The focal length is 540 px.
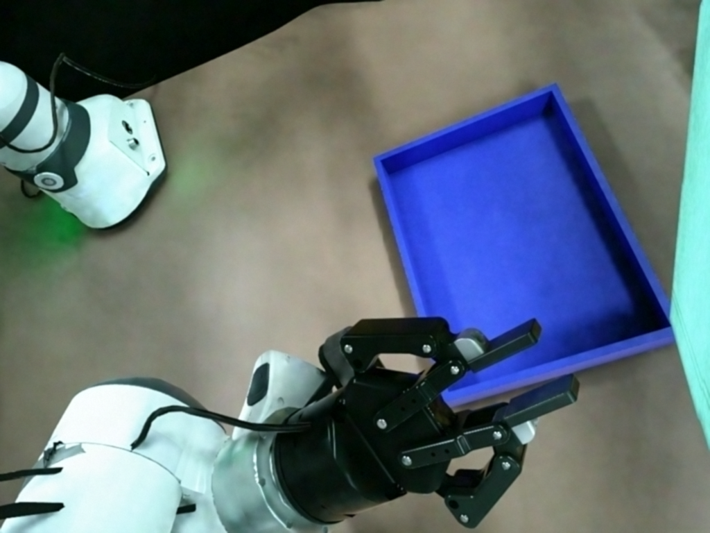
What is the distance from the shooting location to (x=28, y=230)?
89.3cm

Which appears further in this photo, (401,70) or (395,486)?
(401,70)

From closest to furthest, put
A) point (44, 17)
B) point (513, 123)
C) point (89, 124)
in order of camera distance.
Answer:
1. point (513, 123)
2. point (89, 124)
3. point (44, 17)

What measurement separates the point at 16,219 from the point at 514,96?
0.819 meters

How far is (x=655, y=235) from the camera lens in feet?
1.810

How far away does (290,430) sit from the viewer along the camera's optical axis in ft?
1.105

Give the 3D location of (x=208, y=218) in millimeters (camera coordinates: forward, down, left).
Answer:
(767, -68, 208)

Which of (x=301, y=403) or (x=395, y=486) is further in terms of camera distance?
(x=301, y=403)

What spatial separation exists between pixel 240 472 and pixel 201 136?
608mm

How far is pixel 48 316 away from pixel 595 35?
2.770 feet

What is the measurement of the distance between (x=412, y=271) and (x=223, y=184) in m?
0.340

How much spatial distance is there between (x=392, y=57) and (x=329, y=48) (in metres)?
0.108

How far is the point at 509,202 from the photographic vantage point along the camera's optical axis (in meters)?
0.614

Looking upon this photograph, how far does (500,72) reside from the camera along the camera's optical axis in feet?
2.251

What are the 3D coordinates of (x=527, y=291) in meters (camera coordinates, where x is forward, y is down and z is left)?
(0.571, 0.027, -0.182)

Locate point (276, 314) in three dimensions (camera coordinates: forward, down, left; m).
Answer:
(0.672, 0.059, 0.098)

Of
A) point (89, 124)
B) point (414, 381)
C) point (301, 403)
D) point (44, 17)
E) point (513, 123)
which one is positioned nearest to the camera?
point (414, 381)

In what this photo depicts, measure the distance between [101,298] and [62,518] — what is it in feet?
1.740

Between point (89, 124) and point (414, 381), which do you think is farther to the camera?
point (89, 124)

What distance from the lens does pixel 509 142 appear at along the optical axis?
64.1 cm

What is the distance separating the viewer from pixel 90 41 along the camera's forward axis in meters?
0.820

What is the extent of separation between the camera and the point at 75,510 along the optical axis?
12.07 inches

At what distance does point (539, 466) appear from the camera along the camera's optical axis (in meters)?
0.513
